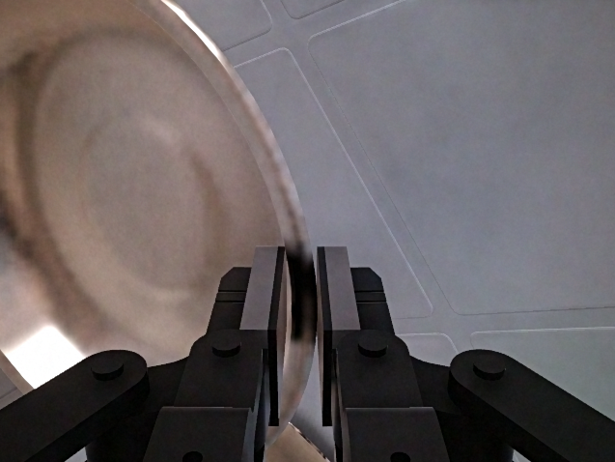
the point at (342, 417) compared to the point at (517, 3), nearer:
The point at (342, 417)
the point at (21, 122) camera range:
8.5 inches
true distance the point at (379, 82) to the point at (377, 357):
4.6 inches
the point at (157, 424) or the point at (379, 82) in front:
The point at (157, 424)
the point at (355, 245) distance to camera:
9.2 inches
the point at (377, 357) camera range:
4.2 inches
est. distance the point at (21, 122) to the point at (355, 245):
4.7 inches
